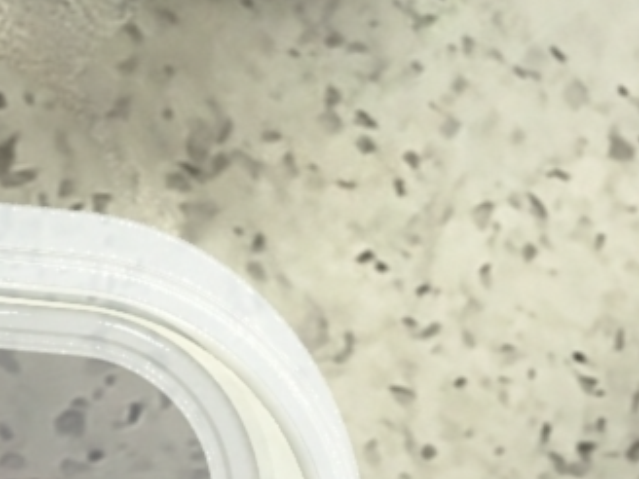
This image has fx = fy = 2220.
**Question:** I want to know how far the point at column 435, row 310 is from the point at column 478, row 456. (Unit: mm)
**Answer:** ~24 mm

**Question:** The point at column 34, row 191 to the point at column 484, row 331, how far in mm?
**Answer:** ~75 mm

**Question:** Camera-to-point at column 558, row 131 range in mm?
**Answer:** ~356 mm

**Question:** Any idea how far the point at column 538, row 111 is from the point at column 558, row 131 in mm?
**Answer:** ~4 mm

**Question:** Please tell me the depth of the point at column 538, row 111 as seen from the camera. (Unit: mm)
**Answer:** ~355 mm

